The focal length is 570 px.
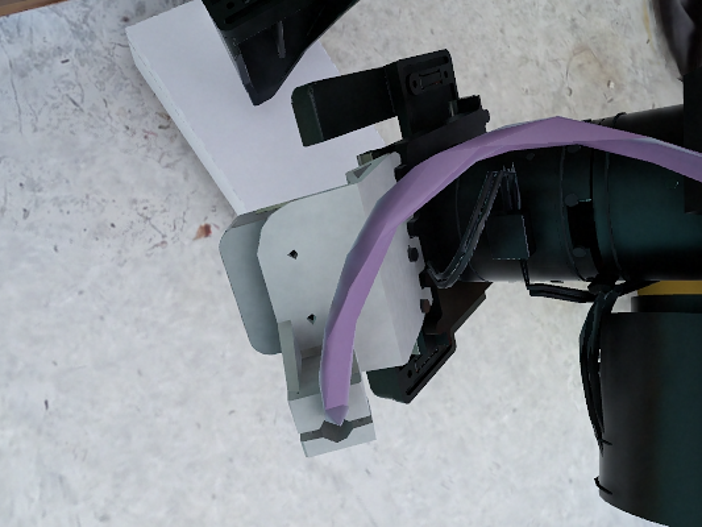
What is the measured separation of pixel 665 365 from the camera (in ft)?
0.53

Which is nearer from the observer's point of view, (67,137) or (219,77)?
(219,77)

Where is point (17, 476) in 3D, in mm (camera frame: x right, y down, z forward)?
(-194, 124, 321)

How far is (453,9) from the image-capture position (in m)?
0.42

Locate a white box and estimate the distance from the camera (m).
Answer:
(225,189), 0.341 m

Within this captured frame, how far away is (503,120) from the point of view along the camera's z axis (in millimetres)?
416

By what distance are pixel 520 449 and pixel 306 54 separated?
0.30 m

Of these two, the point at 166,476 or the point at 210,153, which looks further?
the point at 166,476

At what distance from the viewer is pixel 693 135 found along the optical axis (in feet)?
0.46

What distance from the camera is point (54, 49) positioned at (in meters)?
0.35

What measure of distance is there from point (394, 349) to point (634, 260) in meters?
0.08

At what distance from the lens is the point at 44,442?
12.81 inches

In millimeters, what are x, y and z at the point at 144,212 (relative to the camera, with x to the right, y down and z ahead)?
(-131, -32, 351)

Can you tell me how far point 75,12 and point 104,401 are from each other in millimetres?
246

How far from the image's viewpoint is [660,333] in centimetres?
16.4

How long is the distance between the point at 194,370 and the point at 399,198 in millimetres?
279

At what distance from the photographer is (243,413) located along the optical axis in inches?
13.93

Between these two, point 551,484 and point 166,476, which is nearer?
point 166,476
